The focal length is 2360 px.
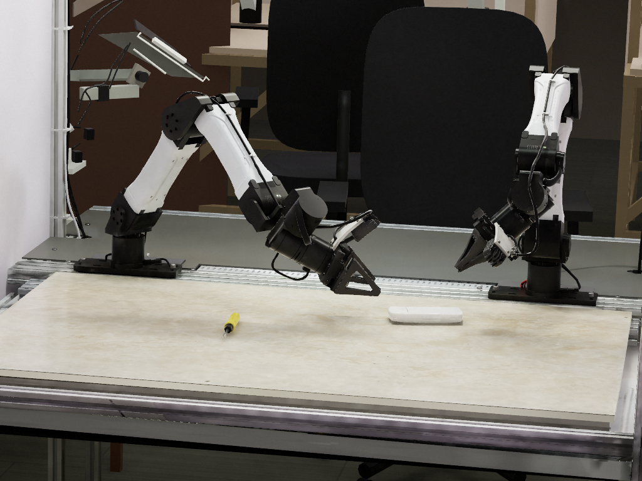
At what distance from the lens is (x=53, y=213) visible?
478.6cm

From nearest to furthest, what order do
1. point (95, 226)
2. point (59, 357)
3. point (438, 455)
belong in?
point (438, 455) → point (59, 357) → point (95, 226)

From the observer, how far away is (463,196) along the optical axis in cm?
587.1

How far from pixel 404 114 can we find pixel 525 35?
360 mm

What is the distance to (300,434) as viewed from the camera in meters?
3.68

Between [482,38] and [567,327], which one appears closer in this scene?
[567,327]

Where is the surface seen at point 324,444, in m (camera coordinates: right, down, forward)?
(0.005, 0.319, 3.676)

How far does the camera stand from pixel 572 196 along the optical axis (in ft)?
18.70

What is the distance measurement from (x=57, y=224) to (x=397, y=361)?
3.647 feet

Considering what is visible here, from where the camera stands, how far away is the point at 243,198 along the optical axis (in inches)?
164.54

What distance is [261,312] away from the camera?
4.23m

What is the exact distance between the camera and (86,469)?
520.8 centimetres

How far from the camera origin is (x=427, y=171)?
587.1cm

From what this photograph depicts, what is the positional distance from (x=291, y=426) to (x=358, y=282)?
59.7cm

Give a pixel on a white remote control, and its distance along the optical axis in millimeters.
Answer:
[446,314], 4180 millimeters

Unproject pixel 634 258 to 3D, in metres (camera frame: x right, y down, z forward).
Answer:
(0.629, 0.036, 4.737)

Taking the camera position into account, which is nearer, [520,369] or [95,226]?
[520,369]

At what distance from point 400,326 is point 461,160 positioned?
1.76 m
